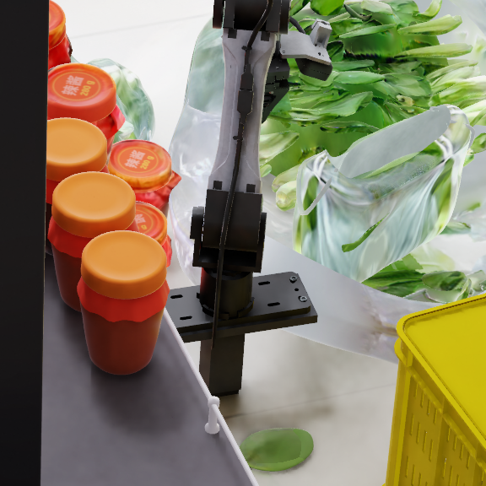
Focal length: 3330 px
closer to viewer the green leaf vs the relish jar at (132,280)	relish jar
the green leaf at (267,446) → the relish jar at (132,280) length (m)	0.74
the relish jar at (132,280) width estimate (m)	0.09
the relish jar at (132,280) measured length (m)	0.15
